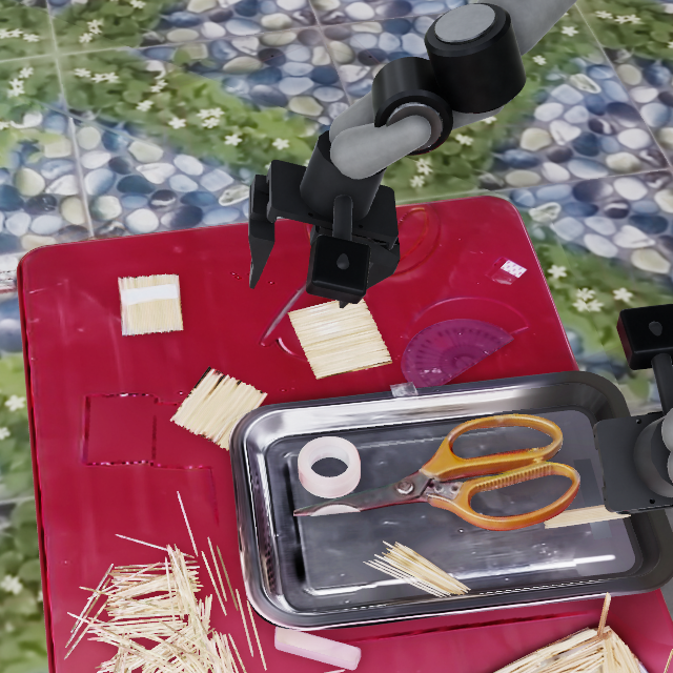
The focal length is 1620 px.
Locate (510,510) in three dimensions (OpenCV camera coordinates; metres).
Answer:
(0.132, 0.132, 1.234)

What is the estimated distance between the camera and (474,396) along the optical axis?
1.30 meters

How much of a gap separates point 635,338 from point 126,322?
0.45 metres

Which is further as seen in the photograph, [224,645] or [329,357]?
[329,357]

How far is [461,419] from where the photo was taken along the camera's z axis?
129.8cm

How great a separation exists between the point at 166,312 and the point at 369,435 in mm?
219

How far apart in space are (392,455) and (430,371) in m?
0.10

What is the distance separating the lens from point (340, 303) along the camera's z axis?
4.355ft

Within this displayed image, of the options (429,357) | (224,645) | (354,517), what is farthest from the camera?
(429,357)

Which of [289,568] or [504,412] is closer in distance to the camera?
[289,568]

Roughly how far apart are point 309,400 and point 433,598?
20.3 centimetres

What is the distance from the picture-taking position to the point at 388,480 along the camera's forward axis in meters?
1.26

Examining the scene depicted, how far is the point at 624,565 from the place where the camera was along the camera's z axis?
1200 mm

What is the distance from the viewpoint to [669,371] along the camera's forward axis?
1136 millimetres

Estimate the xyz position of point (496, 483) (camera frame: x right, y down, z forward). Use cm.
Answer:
(12.2, 11.2, 123.6)

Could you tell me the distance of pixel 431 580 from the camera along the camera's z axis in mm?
1188

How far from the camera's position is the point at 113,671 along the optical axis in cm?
114.0
